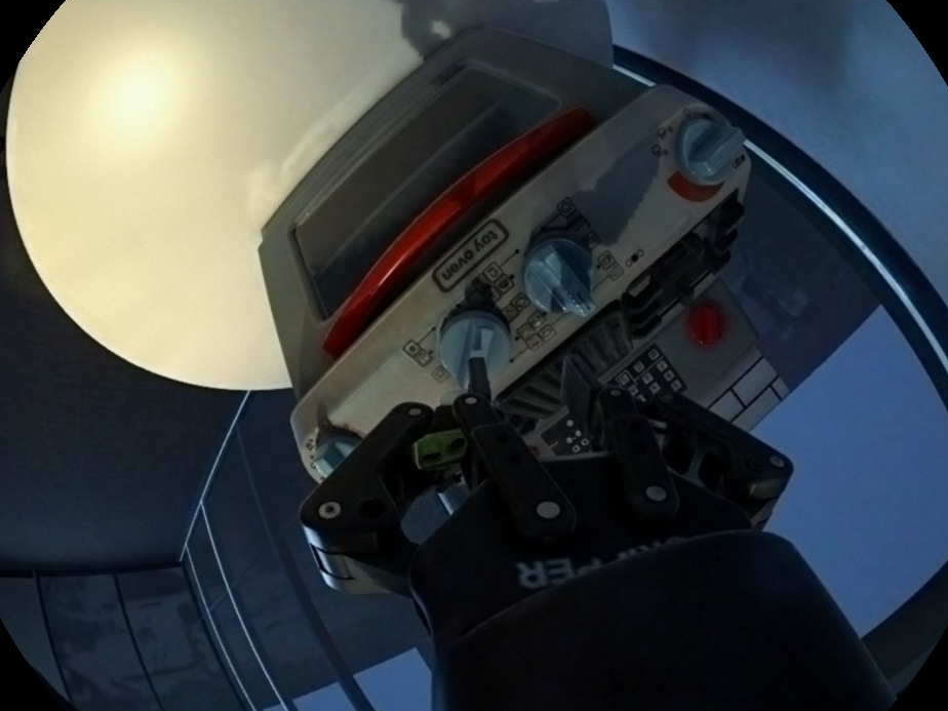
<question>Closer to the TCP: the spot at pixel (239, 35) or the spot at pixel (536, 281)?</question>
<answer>the spot at pixel (536, 281)</answer>
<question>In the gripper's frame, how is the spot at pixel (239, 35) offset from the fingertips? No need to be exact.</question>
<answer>left: 24 centimetres, then up: 28 centimetres, then forward: 18 centimetres</answer>
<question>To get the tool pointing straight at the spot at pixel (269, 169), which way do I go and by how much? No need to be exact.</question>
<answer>left: 25 centimetres, then up: 14 centimetres</answer>
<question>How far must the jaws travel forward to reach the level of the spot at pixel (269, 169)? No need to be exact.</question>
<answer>around 27 centimetres</answer>
